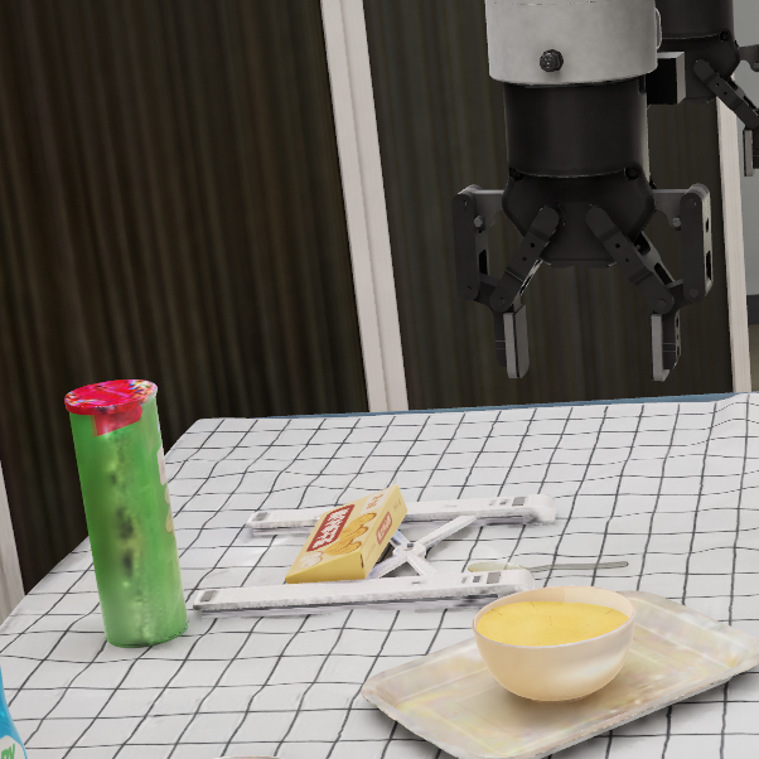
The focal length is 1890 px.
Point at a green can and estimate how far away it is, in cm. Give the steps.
Location: (131, 593)
Edges: (113, 413), (150, 646)
Span in the image = sqrt((150 - 113)^2 + (646 - 413)^2) = 236 px
True span: about 19.3 cm
Depth = focal length * true span / span in the image = 1890 * 19.3 / 236 = 154.6 cm
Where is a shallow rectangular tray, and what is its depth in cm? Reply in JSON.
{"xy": [711, 652], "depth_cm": 138.1}
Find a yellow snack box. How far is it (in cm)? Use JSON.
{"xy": [352, 535], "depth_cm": 157.7}
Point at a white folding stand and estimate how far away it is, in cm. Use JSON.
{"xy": [475, 513], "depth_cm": 168.1}
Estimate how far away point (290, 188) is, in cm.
216.2
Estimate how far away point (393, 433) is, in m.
1.971
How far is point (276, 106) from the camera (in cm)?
213.1
